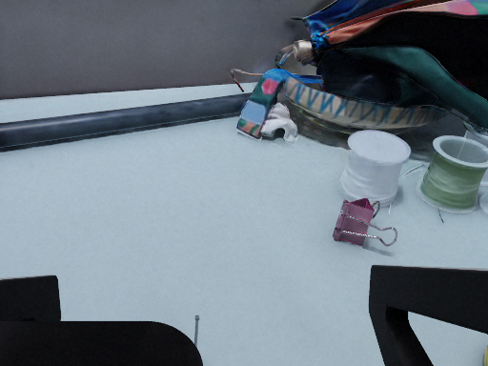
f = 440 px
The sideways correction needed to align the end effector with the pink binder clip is 3.4 inches right.
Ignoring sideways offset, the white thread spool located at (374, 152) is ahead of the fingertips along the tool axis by 8.6 inches.
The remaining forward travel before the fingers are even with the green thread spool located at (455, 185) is 8.9 inches.
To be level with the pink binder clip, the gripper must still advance 7.1 inches.
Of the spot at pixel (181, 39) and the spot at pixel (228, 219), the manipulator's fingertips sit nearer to the spot at pixel (228, 219).
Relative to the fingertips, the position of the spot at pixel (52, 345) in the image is lower.
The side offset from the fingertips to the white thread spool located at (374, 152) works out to 4.2 inches right.
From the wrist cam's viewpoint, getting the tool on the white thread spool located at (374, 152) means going up.
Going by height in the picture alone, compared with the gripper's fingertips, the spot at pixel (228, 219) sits higher.
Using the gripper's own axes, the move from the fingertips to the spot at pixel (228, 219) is 0.1 inches left, 1.5 inches down and 7.9 inches forward.
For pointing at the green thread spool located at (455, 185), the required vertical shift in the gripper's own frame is down.
